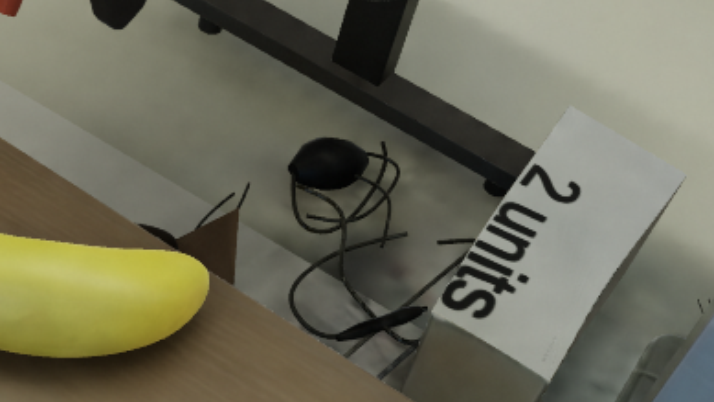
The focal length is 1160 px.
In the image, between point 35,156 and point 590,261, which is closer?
point 590,261

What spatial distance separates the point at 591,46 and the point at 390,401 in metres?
1.59

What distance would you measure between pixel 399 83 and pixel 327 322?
1.297 feet

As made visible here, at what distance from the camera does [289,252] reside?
136.6 centimetres

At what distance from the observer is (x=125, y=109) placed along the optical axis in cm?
147.7

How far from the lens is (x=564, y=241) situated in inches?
48.12

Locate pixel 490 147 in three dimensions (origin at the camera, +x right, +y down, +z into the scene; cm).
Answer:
(17.4, -6.9, 150.1)

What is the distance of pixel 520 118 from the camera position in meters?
1.67

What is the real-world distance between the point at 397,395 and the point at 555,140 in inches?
39.88

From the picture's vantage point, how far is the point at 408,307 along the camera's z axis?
1332 millimetres

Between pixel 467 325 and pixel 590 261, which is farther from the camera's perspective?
pixel 590 261

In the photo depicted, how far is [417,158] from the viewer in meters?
1.55

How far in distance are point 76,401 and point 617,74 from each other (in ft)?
5.25

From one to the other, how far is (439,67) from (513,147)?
25.4cm

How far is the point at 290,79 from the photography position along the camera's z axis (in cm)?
160.5

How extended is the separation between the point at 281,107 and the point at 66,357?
124.7 centimetres

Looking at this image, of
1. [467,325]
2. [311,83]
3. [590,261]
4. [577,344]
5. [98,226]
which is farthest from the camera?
[311,83]

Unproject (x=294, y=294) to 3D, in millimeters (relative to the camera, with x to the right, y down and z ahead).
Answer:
(-71, 107, 1320)

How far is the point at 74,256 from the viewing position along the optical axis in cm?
31.9

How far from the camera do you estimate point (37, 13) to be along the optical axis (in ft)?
5.16

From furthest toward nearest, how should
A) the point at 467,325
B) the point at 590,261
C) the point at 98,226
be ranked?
the point at 590,261
the point at 467,325
the point at 98,226

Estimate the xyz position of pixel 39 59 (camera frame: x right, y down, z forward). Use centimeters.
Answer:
(-40.6, -18.1, 150.6)

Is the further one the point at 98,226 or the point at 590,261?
the point at 590,261
